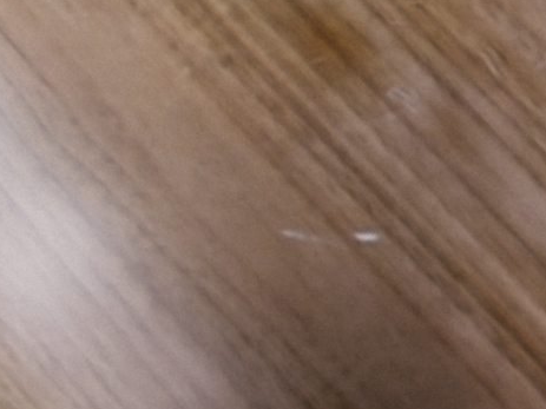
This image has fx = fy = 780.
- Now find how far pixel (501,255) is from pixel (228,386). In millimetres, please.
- Around 74mm.
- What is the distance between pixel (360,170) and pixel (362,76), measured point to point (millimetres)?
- 24mm or so.
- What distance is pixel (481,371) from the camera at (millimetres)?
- 194mm, roughly.
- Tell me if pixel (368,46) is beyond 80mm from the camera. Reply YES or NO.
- YES
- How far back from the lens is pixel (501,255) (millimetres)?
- Close to 197mm.
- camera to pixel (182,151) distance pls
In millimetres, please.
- Close to 190mm.
